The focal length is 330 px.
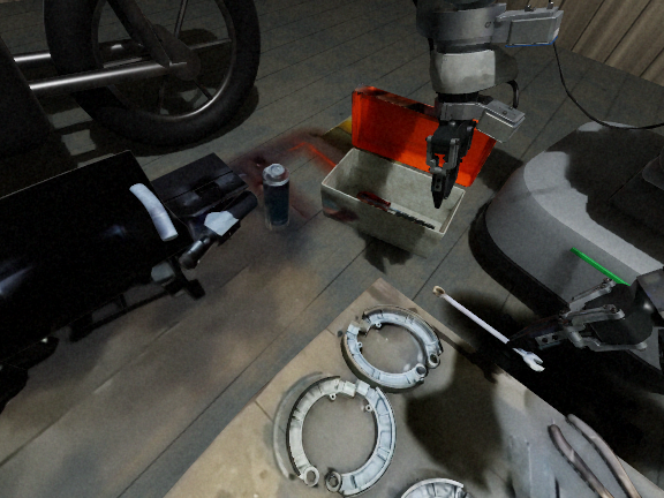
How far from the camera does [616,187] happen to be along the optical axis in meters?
0.763

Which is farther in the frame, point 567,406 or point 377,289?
point 567,406

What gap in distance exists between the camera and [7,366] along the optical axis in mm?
531

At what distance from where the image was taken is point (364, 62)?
1.674m

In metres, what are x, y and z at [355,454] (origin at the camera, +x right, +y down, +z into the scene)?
(0.027, 0.253, 0.405)

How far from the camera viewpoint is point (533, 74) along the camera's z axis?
1785 millimetres

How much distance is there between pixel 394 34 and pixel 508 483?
218.5 centimetres

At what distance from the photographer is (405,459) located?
16.17 inches

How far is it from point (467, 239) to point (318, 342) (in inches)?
26.58

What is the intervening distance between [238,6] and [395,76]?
92.6 cm

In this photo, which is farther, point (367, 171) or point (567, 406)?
point (367, 171)

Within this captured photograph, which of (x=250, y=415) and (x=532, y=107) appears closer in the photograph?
(x=250, y=415)

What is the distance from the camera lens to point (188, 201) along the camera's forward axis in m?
0.850

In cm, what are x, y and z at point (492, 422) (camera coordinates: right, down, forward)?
(21.2, 23.1, 45.3)

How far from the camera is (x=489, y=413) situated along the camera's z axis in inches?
18.08

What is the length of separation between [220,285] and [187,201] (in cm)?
25.0

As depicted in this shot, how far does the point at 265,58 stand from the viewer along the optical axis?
158.5 cm
